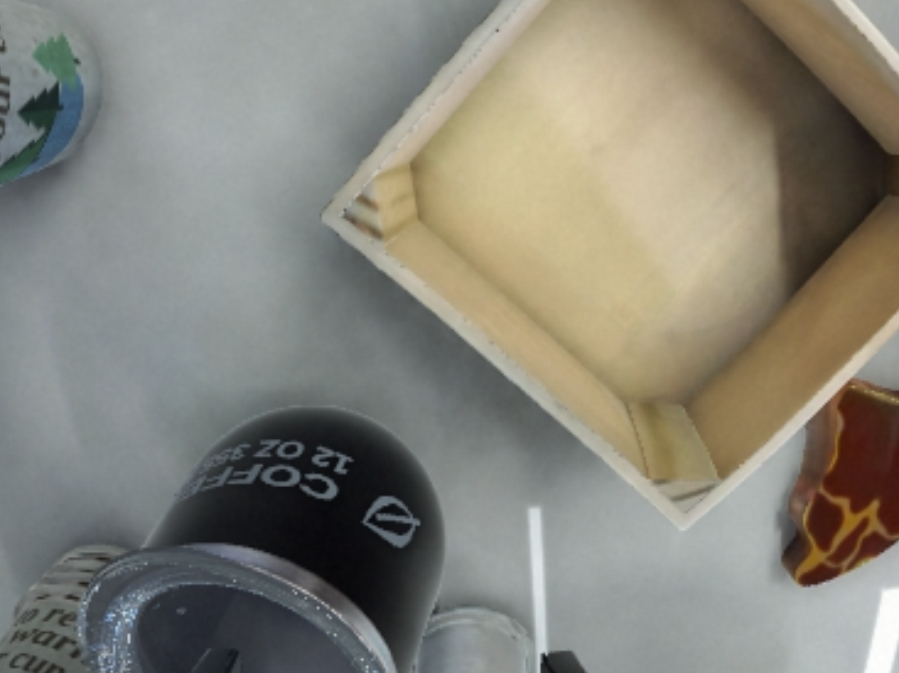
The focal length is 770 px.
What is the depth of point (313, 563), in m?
0.174
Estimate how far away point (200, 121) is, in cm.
24.8
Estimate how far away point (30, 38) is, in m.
0.197
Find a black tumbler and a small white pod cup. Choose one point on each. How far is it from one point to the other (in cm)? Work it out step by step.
Black tumbler: pixel (347, 519), depth ≈ 19.4 cm
Small white pod cup: pixel (467, 657), depth ≈ 27.1 cm
Difference across the image ≈ 7.7 cm
Depth difference = 27.1 - 19.4 = 7.7 cm
Straight-line distance = √(difference across the image² + depth difference²) = √(7.7² + 7.7²) = 10.9 cm
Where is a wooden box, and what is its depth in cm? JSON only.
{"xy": [720, 153], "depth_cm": 22.3}
